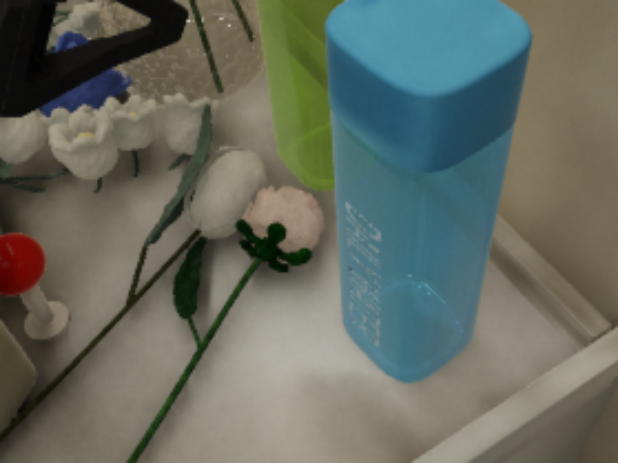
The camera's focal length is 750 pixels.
1. Give the depth of pixel [3, 437] relative to the camera.
About 37.4 cm from the camera.
2. Which is further into the scene, pixel [610, 21] or the white tulip at [202, 189]?
Looks like the white tulip at [202, 189].
3. If I'm looking through this camera, how far away is the light blue water bottle at [390, 273]?
31.6 cm, roughly.
4. Camera distance of pixel [118, 375]?
40.2 cm or so.
5. Can you tell how far pixel [455, 100] is from the camera?
Somewhere near 23.5 cm.
6. What's the distance to pixel [315, 446] from the camera position?
Close to 37.3 cm.
7. depth of pixel [111, 105]
Roughly 47.2 cm from the viewpoint.
